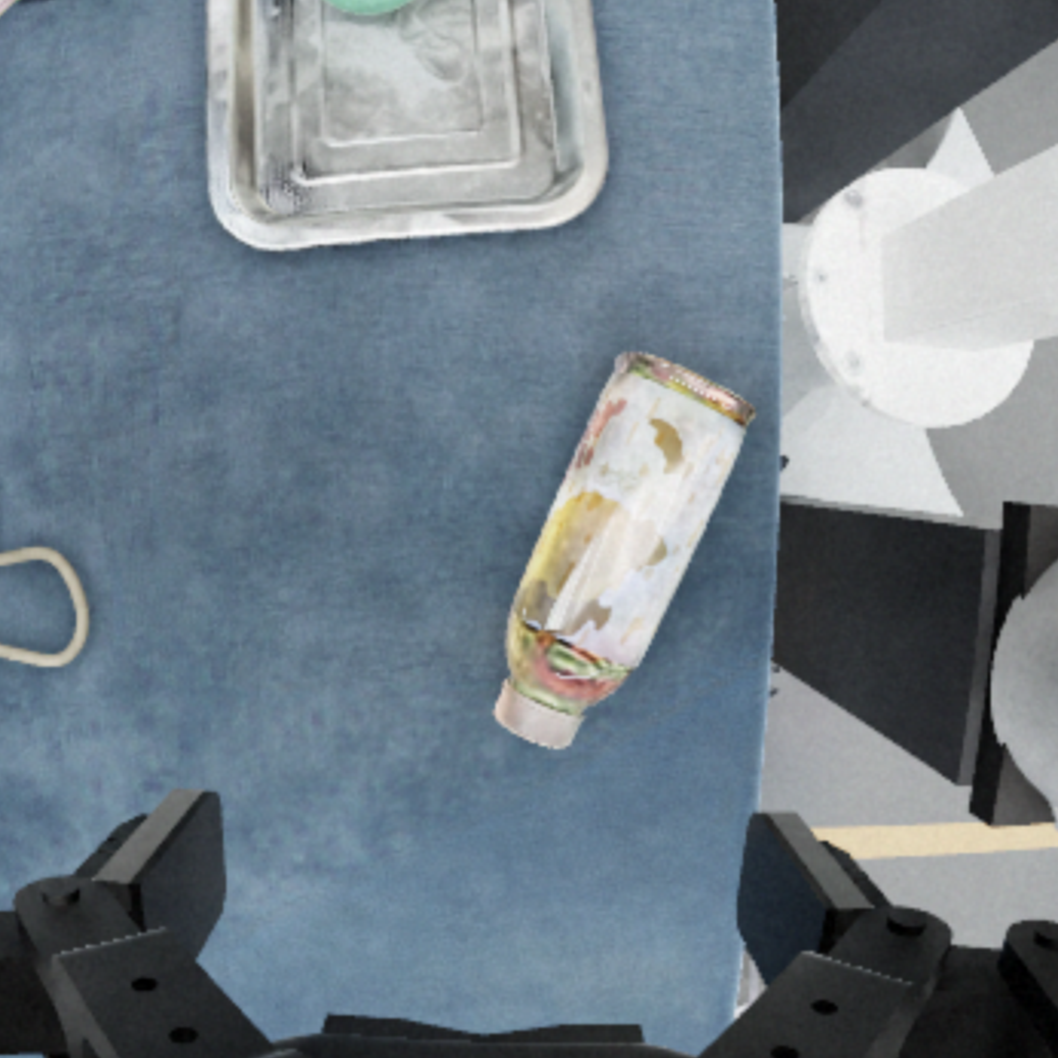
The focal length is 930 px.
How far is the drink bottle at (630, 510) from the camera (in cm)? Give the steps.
Physical span ≈ 15.1 cm
Endpoints: (545, 706), (691, 373)
Span in pixels = sqrt((691 - 545)^2 + (706 - 373)^2) = 364 px
Distance from the camera = focal length * physical span / span in pixels = 930 * 15.1 / 364 = 38.6 cm
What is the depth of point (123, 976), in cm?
7.5
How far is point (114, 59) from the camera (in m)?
0.379
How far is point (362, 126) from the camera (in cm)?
39.1
